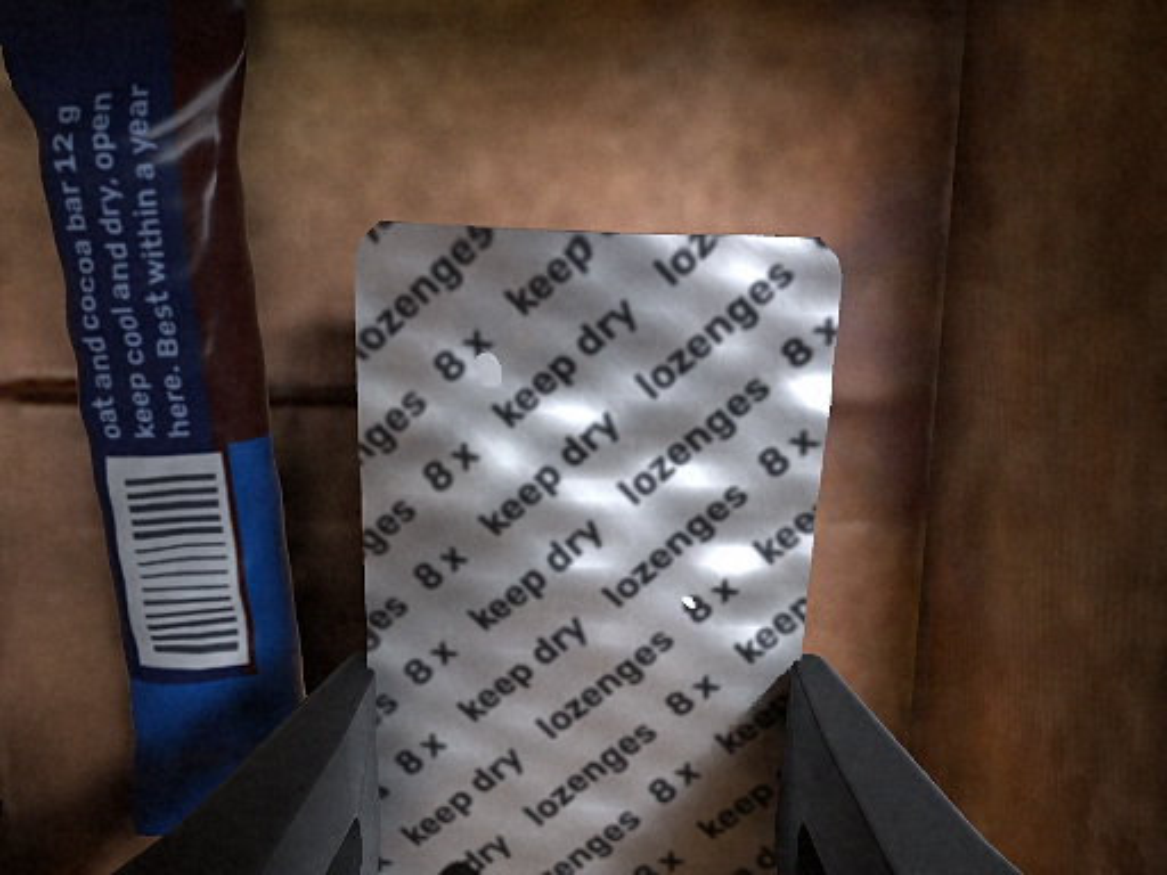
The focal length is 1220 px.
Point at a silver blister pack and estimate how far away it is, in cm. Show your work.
Location: (580, 725)
Edge pixels: (362, 548), (810, 548)
Apparent size = 810 - 362 = 448 px
Physical size: about 3.8 cm
Distance from the camera = focal length * physical size / apparent size = 1220 * 3.8 / 448 = 10.3 cm
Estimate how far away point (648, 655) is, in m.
0.107
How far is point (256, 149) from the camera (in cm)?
15.5
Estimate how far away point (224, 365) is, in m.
0.151
